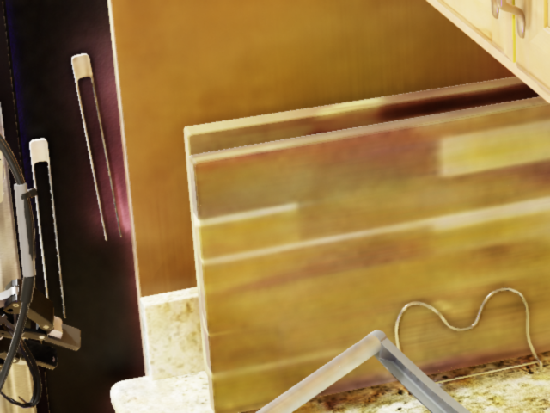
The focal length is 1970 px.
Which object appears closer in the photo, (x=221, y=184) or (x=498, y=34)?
(x=498, y=34)

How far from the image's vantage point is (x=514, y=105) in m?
2.183

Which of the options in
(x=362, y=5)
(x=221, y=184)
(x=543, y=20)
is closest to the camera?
(x=543, y=20)

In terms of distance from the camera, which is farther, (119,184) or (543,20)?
(119,184)

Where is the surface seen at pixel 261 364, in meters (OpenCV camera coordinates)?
(-0.015, 0.177, 2.208)

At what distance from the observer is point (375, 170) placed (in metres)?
2.154

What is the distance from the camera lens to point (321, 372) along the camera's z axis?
6.261 ft

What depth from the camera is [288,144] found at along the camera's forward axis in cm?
211.9

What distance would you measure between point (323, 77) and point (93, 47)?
0.885 ft

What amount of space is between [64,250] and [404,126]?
16.89 inches

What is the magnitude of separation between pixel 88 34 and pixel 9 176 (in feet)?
0.615

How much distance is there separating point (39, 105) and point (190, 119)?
0.561 ft

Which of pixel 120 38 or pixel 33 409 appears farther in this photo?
pixel 33 409

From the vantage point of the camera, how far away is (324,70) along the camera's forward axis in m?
2.263

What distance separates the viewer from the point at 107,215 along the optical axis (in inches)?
89.68

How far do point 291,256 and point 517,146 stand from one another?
0.920 feet

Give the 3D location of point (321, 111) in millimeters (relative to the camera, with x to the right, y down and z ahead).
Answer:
(52, -106, 2204)

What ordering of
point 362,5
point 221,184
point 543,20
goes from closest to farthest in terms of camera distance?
point 543,20, point 221,184, point 362,5

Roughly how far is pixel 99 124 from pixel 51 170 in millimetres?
75

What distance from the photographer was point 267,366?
87.04 inches

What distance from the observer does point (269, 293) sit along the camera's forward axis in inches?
85.67

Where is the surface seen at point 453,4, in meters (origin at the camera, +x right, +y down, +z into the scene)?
(0.173, -0.196, 1.914)

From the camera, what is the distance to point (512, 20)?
5.858ft
